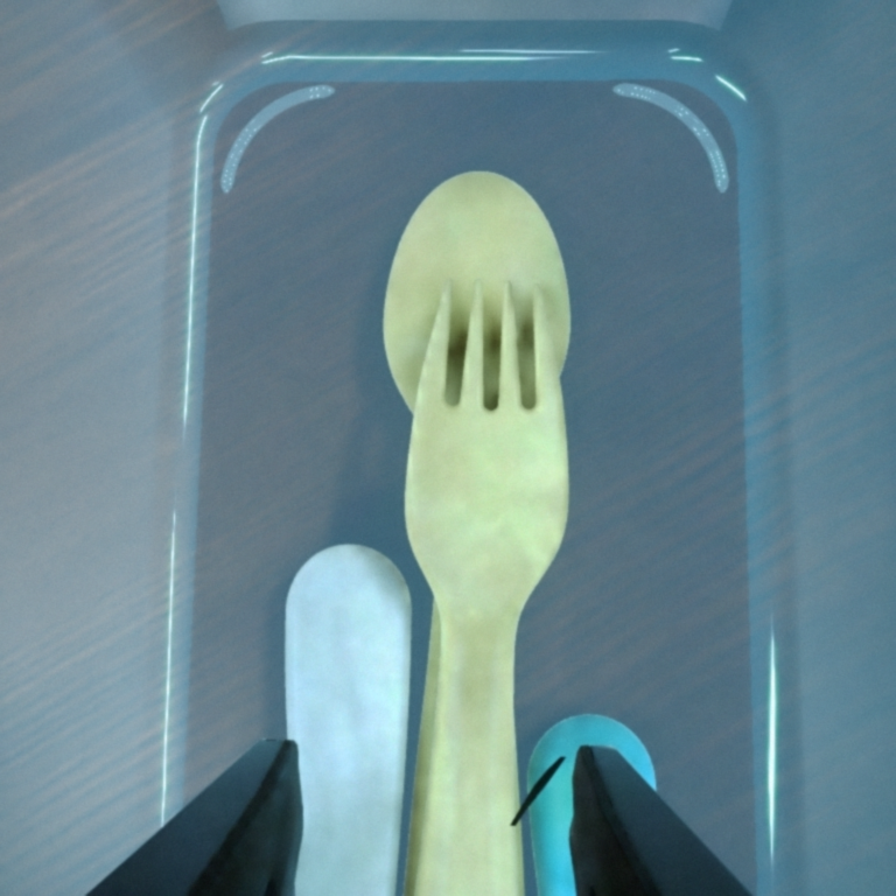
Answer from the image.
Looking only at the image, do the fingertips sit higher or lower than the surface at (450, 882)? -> Higher.
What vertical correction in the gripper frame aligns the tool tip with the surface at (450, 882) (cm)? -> 3.8 cm down.
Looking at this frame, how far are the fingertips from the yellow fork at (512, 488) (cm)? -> 4.6 cm.
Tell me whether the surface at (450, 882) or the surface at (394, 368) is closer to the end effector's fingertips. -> The surface at (450, 882).
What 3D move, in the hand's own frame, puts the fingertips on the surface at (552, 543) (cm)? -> 1.7 cm right, then 1.2 cm up, then 3.8 cm forward.
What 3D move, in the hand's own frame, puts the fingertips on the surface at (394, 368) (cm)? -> 0.9 cm left, then 3.3 cm up, then 6.5 cm forward.
